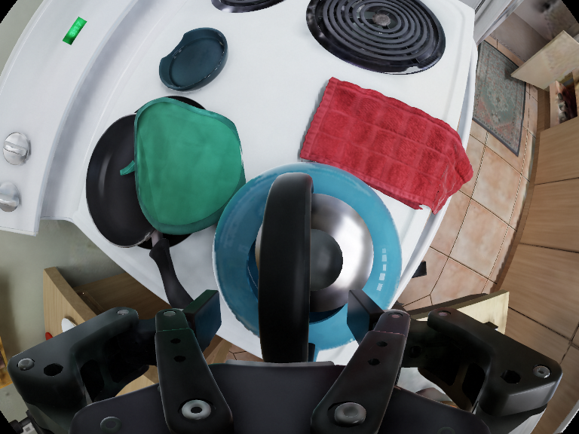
In camera coordinates, pixel <314, 239> has a depth of 14.9 centimetres.
Between pixel <435, 382> and the stove knob at <25, 154>, the one more in the foreground is pixel <435, 382>.
Pixel <524, 331> is at a depth of 65.1 centimetres.
